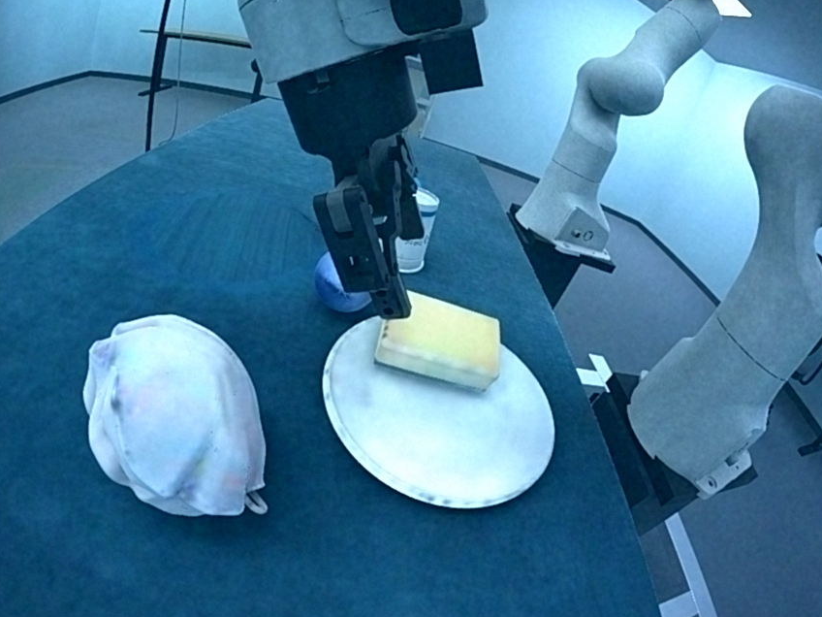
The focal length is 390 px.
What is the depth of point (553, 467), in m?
0.291
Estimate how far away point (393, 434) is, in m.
0.271
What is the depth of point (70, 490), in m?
0.133
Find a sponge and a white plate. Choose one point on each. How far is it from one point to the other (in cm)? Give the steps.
Sponge: pixel (432, 347), depth ≈ 31.3 cm
White plate: pixel (392, 418), depth ≈ 28.3 cm
Offset across the image ≈ 6.0 cm
Depth offset = 31.3 − 28.3 = 3.0 cm
Straight-line distance = √(offset across the image² + depth offset²) = √(6.0² + 3.0²) = 6.7 cm
